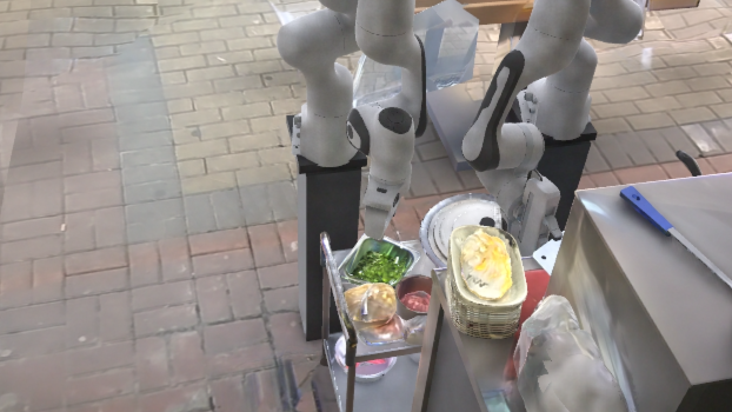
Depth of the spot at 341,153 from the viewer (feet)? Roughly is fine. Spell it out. Seven feet.
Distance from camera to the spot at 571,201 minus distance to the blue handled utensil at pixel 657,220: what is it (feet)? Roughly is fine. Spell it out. Three feet.
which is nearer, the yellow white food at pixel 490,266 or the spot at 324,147 The yellow white food at pixel 490,266.
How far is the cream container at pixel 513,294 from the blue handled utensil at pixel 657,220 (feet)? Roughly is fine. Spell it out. One foot.
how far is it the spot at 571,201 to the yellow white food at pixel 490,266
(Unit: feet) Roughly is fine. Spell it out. Three feet.
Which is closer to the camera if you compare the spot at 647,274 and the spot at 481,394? The spot at 647,274.
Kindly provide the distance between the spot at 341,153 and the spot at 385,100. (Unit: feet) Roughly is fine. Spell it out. One foot.
